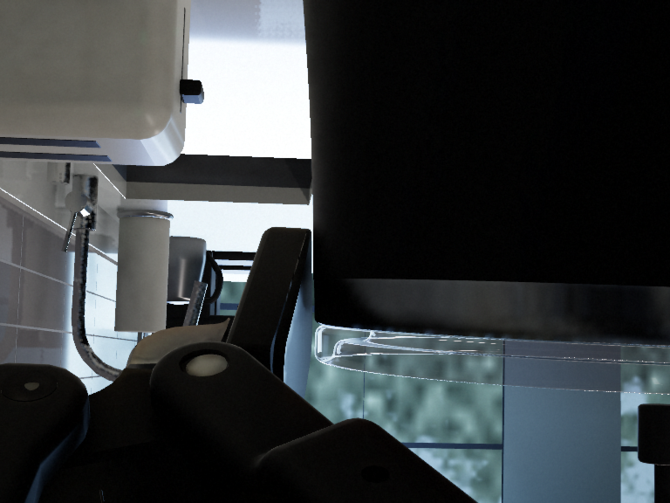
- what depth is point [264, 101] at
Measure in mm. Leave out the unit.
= 1449
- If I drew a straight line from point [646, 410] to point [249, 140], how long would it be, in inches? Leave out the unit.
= 45.3
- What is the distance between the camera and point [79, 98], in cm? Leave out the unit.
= 79.2
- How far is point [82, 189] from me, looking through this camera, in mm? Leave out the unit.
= 2073
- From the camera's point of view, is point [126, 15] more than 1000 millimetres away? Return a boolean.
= false
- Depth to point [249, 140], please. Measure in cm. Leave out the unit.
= 170.9
